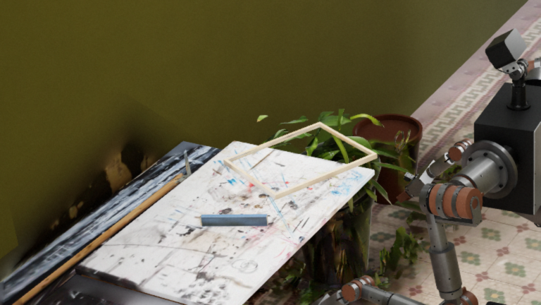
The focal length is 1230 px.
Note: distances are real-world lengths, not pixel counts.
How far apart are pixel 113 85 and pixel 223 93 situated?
2.318 ft

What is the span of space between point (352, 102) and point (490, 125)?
232.5 cm

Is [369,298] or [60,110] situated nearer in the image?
[369,298]

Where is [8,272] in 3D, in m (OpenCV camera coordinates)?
(-0.841, 0.384, 3.961)

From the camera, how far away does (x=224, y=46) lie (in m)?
4.81

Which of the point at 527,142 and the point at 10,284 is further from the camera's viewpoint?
the point at 10,284

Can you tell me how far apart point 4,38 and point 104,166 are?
703mm

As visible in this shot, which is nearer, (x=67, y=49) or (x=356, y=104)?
(x=67, y=49)

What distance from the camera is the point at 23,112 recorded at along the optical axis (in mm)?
3889

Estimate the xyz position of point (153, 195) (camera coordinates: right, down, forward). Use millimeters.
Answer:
(-405, 150, 4277)

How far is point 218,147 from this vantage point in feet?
16.06

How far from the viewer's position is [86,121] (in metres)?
4.16

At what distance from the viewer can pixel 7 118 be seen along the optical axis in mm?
3830

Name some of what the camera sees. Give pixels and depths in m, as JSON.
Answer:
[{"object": "blue rectangular bar", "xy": [229, 220], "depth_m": 4.031}, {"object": "wooden strip", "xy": [58, 275], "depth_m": 3.890}]

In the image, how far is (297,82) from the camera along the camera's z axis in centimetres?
535.1

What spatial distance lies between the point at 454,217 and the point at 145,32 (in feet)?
4.97

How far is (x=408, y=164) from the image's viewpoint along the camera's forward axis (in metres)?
5.56

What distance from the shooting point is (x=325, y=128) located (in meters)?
4.57
